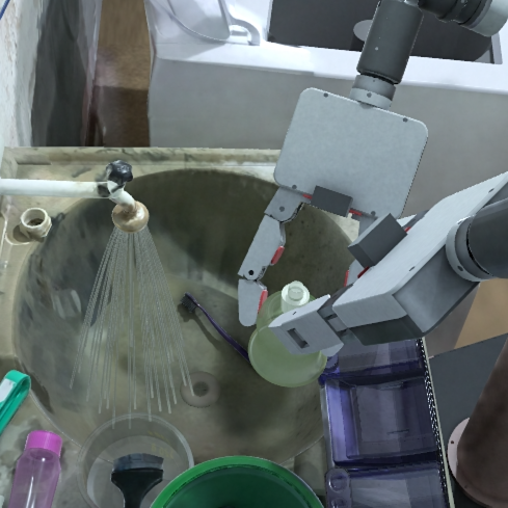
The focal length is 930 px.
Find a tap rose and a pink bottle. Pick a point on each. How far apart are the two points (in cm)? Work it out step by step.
Tap rose: at (124, 225), depth ≈ 111.2 cm
Pink bottle: at (35, 476), depth ≈ 103.1 cm
Difference across the image ≈ 29.1 cm
Depth difference = 111.2 − 103.1 = 8.1 cm
Distance = √(difference across the image² + depth difference²) = √(29.1² + 8.1²) = 30.2 cm
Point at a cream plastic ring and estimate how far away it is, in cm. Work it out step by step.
Location: (46, 224)
Opposite edges: (19, 225), (50, 219)
Span in the image = √((50 − 19)² + (225 − 219)²) = 32 px
True span ≈ 4.3 cm
Depth = focal length × true span / span in the image = 930 × 4.3 / 32 = 125.0 cm
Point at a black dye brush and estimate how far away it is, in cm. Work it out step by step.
Location: (141, 478)
Opposite edges: (111, 480), (163, 480)
Span in the image = 163 − 111 = 52 px
True span ≈ 5.8 cm
Depth = focal length × true span / span in the image = 930 × 5.8 / 52 = 103.7 cm
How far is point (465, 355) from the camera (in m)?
1.885
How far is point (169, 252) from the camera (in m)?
1.478
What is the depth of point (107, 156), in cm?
140.2
